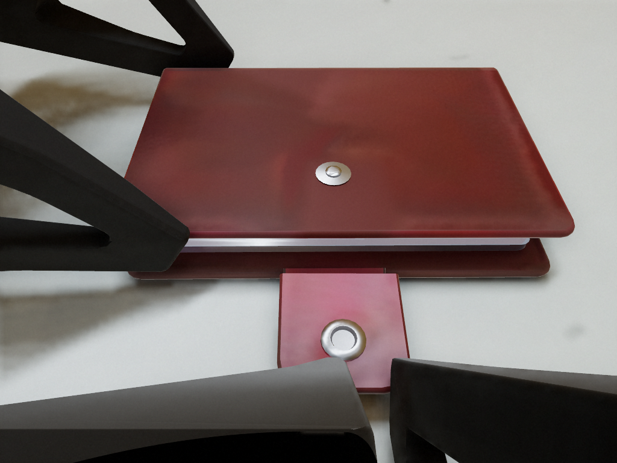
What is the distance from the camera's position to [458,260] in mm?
127

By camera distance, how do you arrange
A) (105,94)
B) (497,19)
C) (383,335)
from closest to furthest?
(383,335)
(105,94)
(497,19)

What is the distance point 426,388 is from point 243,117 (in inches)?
3.94

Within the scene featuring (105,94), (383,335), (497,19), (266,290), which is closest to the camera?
(383,335)

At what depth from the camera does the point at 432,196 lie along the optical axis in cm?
12.1

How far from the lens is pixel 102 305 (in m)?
0.12

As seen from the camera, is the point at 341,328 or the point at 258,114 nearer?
the point at 341,328

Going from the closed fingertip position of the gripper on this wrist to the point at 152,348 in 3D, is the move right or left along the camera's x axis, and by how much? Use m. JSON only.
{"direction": "left", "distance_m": 0.045}

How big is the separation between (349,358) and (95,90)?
5.88 inches

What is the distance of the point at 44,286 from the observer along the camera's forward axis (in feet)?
0.41

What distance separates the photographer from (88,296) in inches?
4.84

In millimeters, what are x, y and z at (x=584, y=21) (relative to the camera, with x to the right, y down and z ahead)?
(127, -96, 229)

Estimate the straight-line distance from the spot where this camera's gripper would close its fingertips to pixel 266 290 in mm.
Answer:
42

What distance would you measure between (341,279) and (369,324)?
1.2cm

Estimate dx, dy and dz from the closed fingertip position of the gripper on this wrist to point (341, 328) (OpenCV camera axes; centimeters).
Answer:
(-0.4, -1.0, 0.7)

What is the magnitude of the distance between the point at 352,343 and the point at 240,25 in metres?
0.18

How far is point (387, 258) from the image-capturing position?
0.13 m

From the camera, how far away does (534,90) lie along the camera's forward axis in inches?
7.43

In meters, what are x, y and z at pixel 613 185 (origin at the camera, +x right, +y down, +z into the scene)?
(0.092, -0.014, 0.152)

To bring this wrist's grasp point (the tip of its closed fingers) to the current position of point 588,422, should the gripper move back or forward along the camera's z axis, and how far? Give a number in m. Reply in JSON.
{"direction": "back", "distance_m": 0.060}

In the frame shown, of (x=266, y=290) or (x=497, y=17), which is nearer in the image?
(x=266, y=290)

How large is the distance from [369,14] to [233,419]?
0.24 m

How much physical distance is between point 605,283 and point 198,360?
0.10 meters

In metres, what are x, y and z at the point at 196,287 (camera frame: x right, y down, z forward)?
(-0.028, 0.014, 0.125)

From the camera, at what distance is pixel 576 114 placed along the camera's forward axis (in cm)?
17.8

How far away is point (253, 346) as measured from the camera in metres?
0.11
